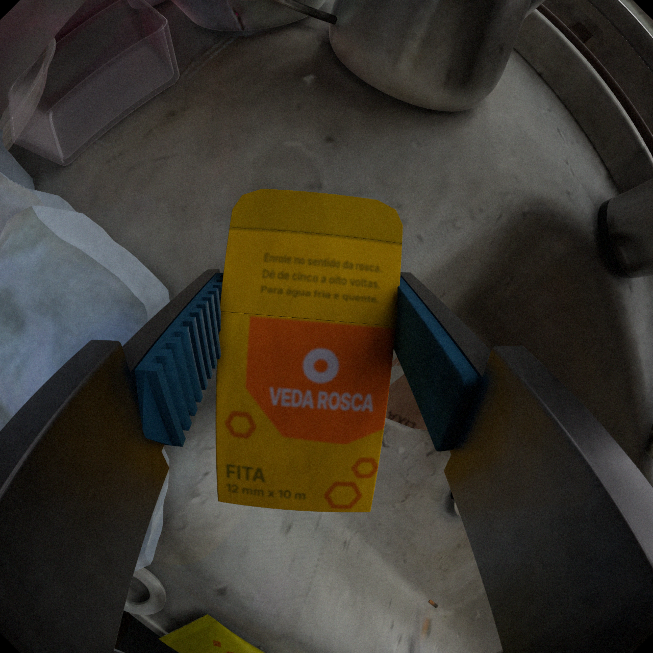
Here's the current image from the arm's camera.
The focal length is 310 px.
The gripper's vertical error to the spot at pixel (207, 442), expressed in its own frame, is 86 mm down.
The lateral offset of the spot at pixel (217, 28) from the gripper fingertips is 62 mm left.
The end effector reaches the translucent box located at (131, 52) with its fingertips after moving 86 mm left, 111 mm up and 59 mm forward.
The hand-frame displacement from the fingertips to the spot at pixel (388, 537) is 71 mm right, 280 mm down and 51 mm forward.
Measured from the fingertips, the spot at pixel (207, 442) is 105 mm away.
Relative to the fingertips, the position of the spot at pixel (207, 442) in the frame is lower.
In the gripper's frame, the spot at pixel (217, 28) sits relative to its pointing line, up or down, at 149 mm up.
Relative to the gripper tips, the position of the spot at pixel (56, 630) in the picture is lower.
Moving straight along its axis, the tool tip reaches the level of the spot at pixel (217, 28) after 123 mm.
